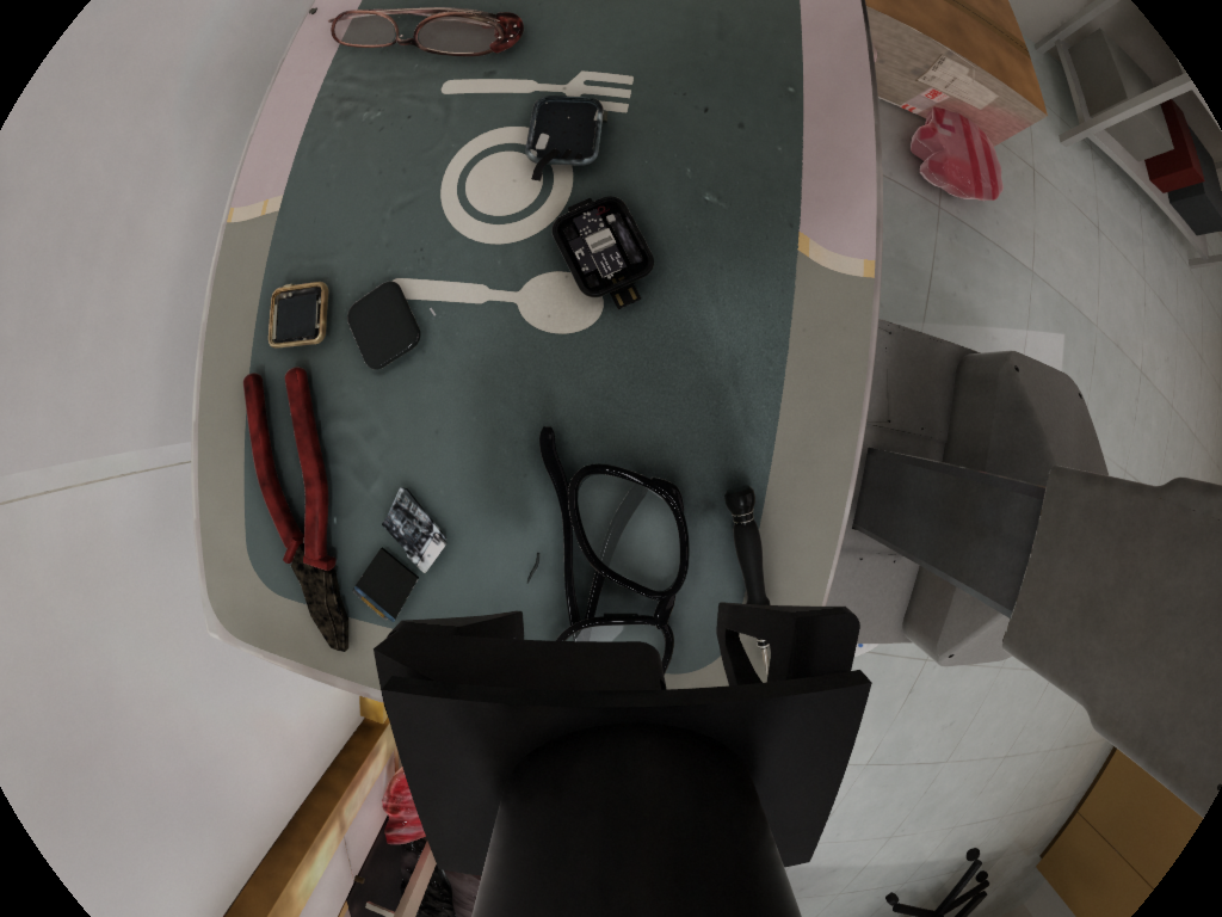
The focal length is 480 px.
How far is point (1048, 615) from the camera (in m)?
0.249
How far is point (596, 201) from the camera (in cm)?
21.3
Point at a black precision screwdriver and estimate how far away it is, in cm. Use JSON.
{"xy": [751, 562], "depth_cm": 23.2}
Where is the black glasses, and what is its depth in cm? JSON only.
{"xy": [615, 535], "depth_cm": 23.6}
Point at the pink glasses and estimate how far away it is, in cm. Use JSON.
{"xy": [464, 32], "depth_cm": 19.0}
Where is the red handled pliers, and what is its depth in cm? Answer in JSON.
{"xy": [312, 552], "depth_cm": 23.2}
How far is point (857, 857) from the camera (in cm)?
104.2
